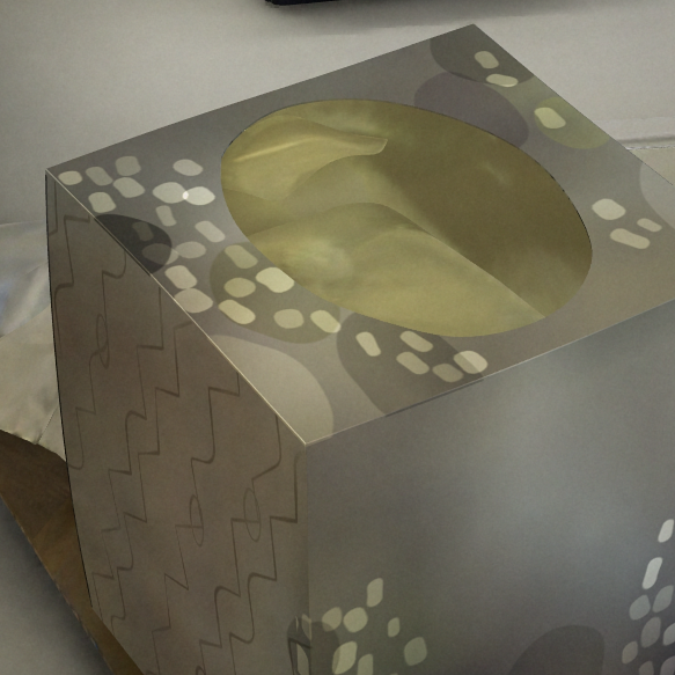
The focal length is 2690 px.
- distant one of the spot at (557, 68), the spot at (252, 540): the spot at (557, 68)
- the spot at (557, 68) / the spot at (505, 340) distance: 40.4 cm
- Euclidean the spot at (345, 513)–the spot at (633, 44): 44.3 cm
